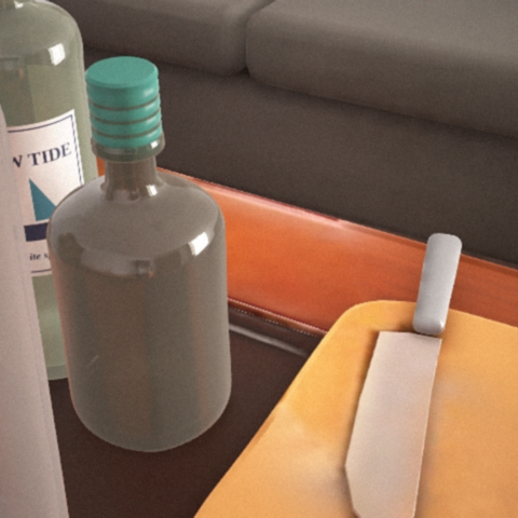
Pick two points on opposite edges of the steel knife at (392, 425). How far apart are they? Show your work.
True size ≈ 3.8 cm
Endpoints: (355, 420), (426, 431)
Apparent size = √((426 − 355)² + (431 − 420)²) = 72 px
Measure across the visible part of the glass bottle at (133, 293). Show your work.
True size ≈ 8.8 cm
Endpoints: (57, 300), (226, 285)
Apparent size = √((226 − 57)² + (300 − 285)²) = 170 px
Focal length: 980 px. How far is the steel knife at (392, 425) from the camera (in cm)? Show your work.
Distance from the camera = focal length × true size / apparent size = 980 × 3.8 / 72 = 51.7 cm
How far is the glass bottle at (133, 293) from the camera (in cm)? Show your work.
Distance from the camera = focal length × true size / apparent size = 980 × 8.8 / 170 = 50.7 cm
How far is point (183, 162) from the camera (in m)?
2.118
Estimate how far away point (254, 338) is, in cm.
62.2
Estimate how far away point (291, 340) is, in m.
0.616
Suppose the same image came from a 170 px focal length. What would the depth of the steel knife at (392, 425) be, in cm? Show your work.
Distance from the camera = focal length × true size / apparent size = 170 × 3.8 / 72 = 9.0 cm
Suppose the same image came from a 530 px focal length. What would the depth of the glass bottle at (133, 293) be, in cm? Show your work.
Distance from the camera = focal length × true size / apparent size = 530 × 8.8 / 170 = 27.4 cm
